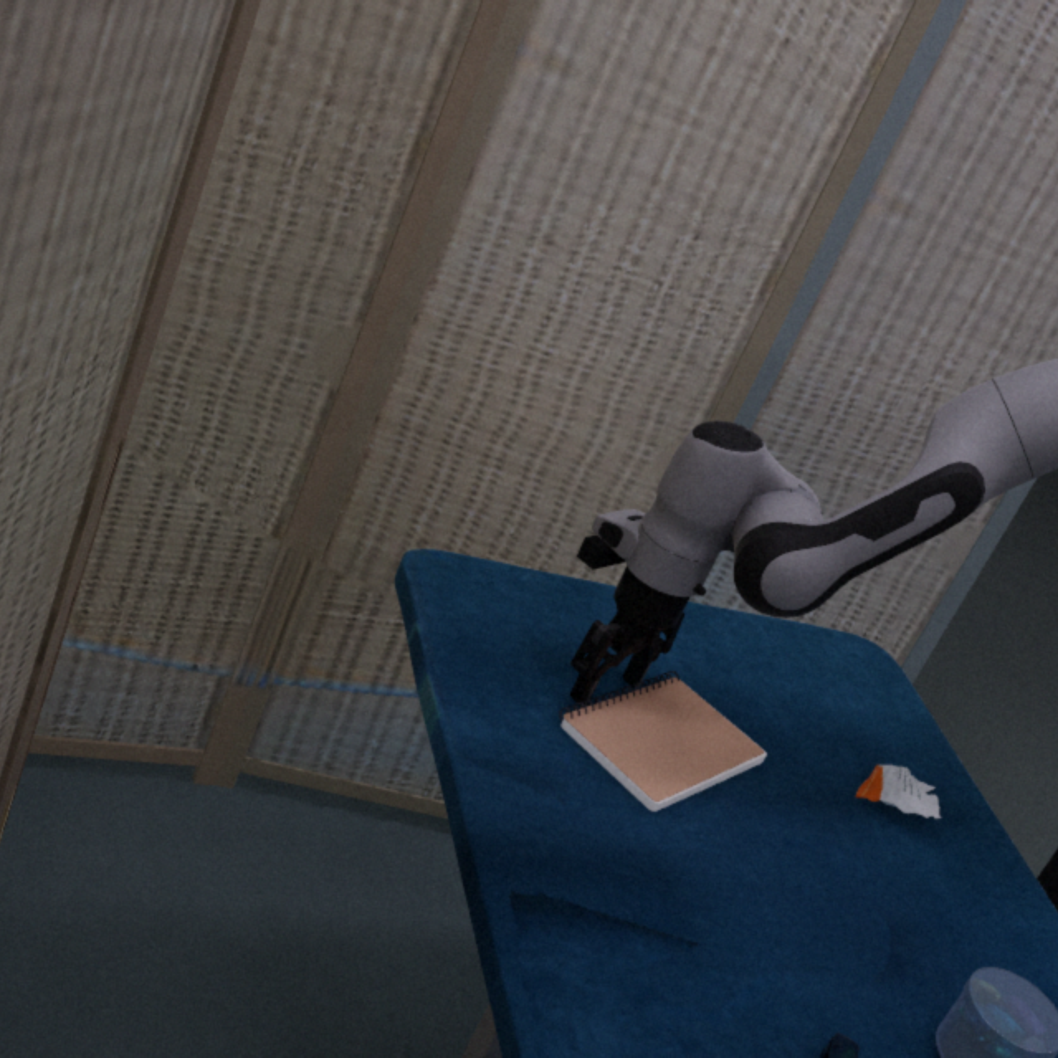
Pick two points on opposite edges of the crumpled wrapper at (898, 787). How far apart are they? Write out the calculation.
True size ≈ 8.3 cm
Edges: (868, 778), (938, 800)
Size in the image = √((938 − 868)² + (800 − 778)²) = 73 px
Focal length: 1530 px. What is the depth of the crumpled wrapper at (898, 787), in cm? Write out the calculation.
Distance = focal length × true size / size in the image = 1530 × 8.3 / 73 = 174.0 cm
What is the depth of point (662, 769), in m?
1.577
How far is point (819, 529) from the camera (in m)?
1.474
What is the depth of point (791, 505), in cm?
152.6
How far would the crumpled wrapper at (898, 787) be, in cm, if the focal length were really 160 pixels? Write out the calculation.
Distance = focal length × true size / size in the image = 160 × 8.3 / 73 = 18.2 cm
